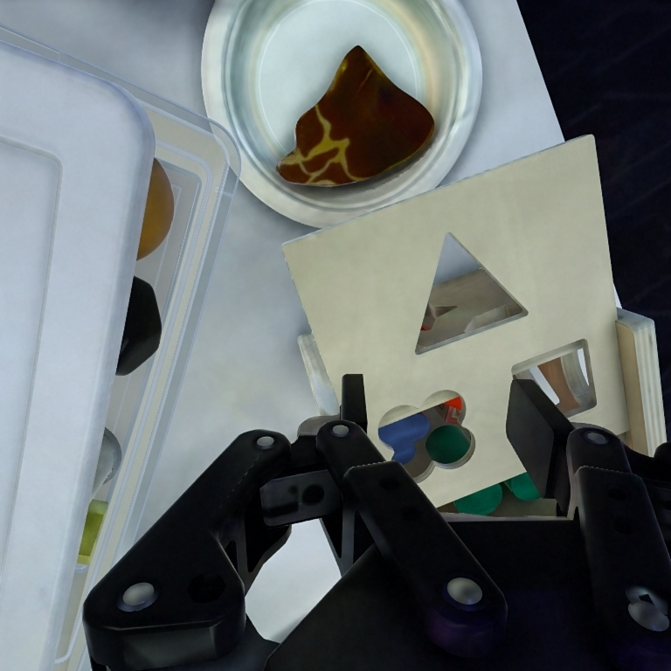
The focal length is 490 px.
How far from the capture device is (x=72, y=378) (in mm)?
175

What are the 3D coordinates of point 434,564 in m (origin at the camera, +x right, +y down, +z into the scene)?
(0.015, 0.035, 0.075)

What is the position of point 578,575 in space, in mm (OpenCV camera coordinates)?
(40, 40, 82)

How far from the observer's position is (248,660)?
0.074m

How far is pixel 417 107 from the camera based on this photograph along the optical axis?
0.278 metres

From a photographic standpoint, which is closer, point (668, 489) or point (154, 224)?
point (668, 489)

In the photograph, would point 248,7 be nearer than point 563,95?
Yes

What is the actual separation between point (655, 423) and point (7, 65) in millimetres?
270

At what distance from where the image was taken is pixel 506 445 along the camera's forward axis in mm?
217

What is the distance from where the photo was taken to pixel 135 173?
0.157m

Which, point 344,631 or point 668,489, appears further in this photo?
point 668,489

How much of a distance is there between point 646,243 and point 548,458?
1.287 meters

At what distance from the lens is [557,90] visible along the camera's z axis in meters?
1.044

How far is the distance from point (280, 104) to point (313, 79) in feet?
0.075

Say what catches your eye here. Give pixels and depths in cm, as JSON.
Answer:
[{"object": "brown slab", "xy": [355, 143], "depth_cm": 27.7}]

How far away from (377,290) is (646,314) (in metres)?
1.312

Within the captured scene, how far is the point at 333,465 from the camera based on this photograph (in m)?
0.110

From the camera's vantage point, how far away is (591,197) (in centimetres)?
19.0
